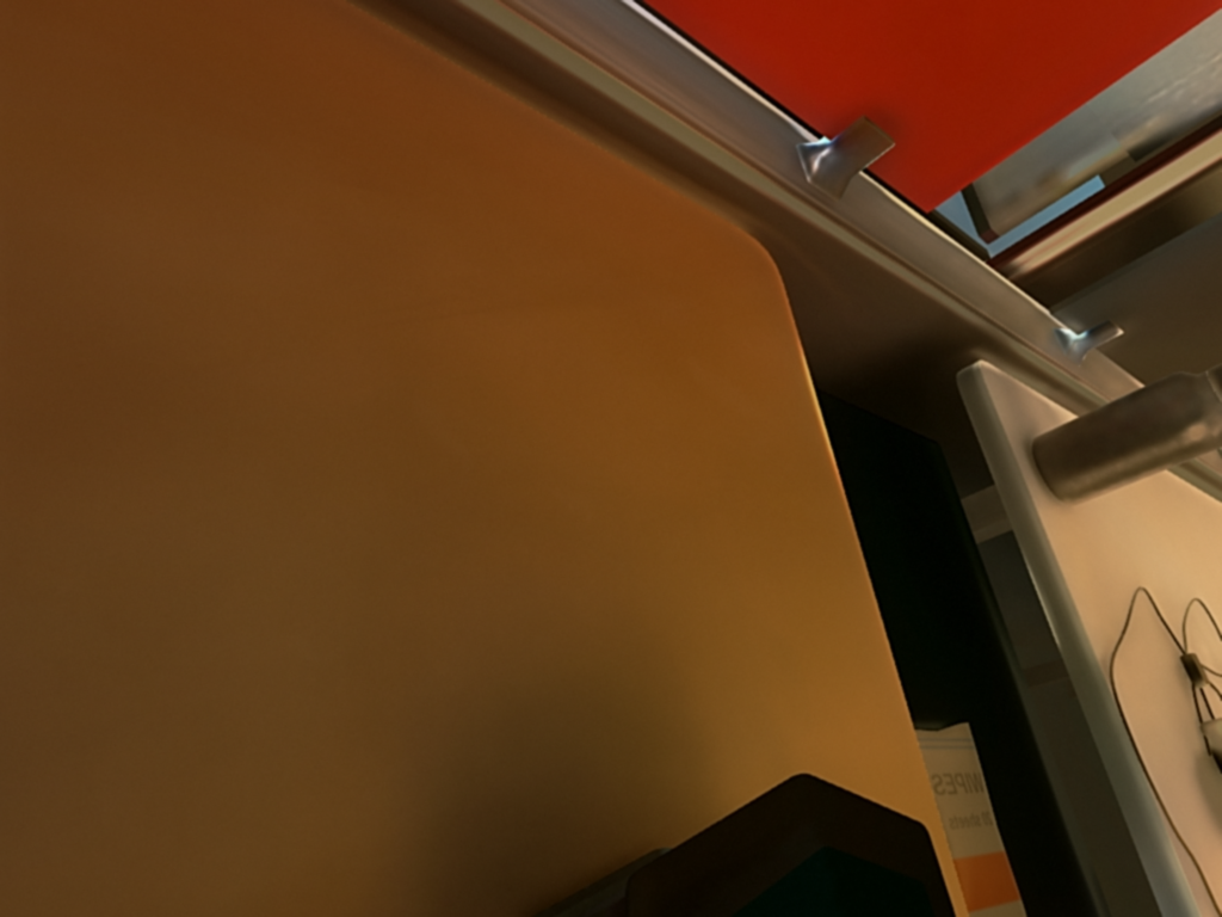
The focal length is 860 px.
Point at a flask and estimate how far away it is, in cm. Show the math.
Pixel: (1146, 435)
Endpoints: (1121, 397), (1153, 475)
Apparent size = √((1153 - 1121)² + (475 - 397)²) = 84 px
Actual size ≈ 8.2 cm
Depth = focal length · actual size / apparent size = 860 · 8.2 / 84 = 84.0 cm
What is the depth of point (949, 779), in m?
0.777
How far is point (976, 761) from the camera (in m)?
0.827
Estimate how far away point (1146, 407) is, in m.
0.829
